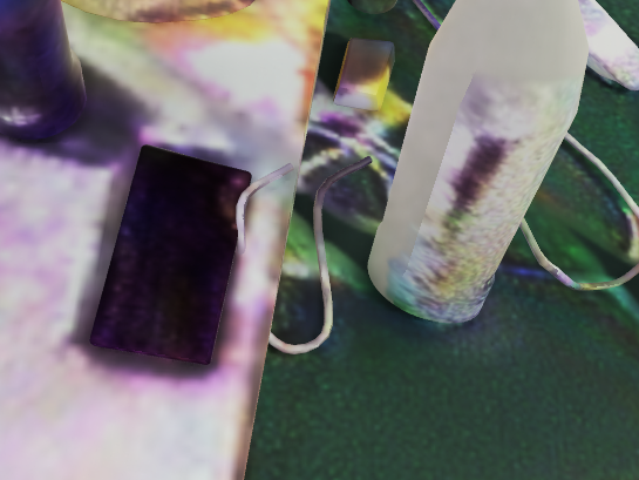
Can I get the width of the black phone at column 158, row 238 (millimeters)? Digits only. 73
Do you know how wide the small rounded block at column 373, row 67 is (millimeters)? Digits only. 38
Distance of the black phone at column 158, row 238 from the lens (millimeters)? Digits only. 582
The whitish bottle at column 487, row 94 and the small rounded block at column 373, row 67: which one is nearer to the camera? whitish bottle
